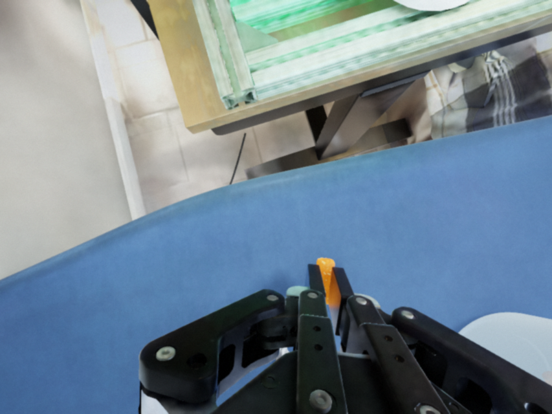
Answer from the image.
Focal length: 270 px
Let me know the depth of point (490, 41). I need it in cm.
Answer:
33.5 centimetres
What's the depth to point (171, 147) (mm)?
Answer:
1140 millimetres
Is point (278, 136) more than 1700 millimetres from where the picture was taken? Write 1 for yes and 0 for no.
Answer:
0
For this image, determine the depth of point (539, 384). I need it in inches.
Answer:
3.1 inches
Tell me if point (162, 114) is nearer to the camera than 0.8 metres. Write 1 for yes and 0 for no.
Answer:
0
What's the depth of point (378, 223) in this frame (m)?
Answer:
0.214 metres
